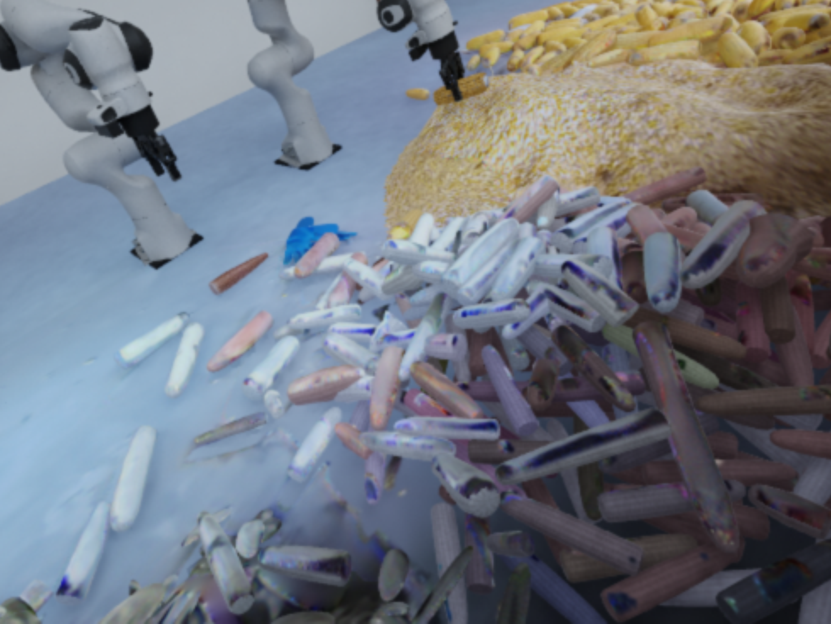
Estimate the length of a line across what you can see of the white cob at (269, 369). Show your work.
Physical size ≈ 15.3 cm
Edge pixels: (246, 395), (298, 339)
Size in pixels = √((298 - 246)² + (395 - 339)²) = 76 px
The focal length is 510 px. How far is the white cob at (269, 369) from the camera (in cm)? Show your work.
Distance = focal length × physical size / size in pixels = 510 × 15.3 / 76 = 102.7 cm
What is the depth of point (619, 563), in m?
0.530
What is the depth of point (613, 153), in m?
1.156
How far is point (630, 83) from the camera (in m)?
1.278
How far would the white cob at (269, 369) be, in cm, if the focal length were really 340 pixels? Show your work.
Distance = focal length × physical size / size in pixels = 340 × 15.3 / 76 = 68.4 cm
